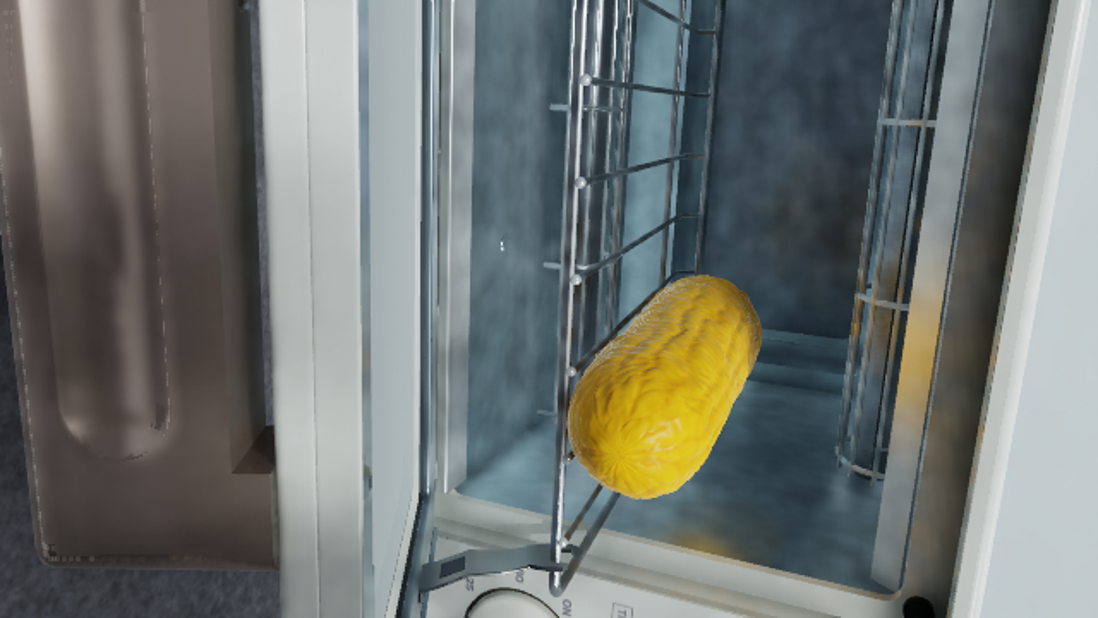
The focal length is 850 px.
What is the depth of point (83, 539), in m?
0.103
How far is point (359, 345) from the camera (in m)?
0.102
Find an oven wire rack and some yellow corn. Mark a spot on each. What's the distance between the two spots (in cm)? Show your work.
Oven wire rack: at (563, 385), depth ≈ 21.2 cm
Yellow corn: at (623, 440), depth ≈ 19.3 cm
Offset across the image ≈ 1.7 cm
Depth offset = 21.2 − 19.3 = 1.9 cm
Distance = √(offset across the image² + depth offset²) = √(1.7² + 1.9²) = 2.5 cm
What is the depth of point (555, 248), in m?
0.352
